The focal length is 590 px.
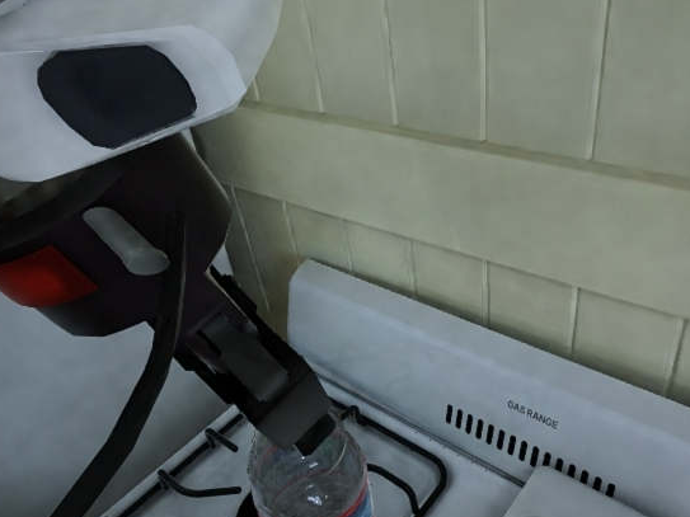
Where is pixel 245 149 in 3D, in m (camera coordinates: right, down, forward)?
(-0.102, -0.113, 0.621)

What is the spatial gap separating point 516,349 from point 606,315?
0.08 meters

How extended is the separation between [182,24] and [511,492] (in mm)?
495

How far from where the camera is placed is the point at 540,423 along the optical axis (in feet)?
1.57

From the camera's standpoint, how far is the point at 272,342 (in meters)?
0.21

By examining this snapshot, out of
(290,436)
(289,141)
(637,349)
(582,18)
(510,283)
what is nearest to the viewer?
(290,436)

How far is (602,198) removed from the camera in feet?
1.28

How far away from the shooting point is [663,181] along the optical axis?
36.6 cm

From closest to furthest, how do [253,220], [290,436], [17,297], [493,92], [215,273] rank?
1. [17,297]
2. [290,436]
3. [215,273]
4. [493,92]
5. [253,220]

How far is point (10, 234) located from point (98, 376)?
0.44 meters

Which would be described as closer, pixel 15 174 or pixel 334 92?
pixel 15 174

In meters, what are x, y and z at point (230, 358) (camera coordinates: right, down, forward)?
(-0.038, 0.034, 0.201)

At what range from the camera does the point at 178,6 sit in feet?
0.43

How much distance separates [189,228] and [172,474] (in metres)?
0.46

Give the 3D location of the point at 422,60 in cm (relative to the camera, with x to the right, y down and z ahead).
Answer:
(6.0, -15.2, 44.9)

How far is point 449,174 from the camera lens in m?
0.47

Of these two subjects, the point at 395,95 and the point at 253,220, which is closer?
the point at 395,95

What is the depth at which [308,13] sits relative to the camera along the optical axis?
498 millimetres

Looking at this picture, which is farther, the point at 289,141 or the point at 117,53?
the point at 289,141

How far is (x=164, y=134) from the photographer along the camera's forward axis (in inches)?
5.61

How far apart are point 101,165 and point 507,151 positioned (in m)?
0.32

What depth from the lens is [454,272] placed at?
1.803 feet

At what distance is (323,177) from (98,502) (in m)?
0.40
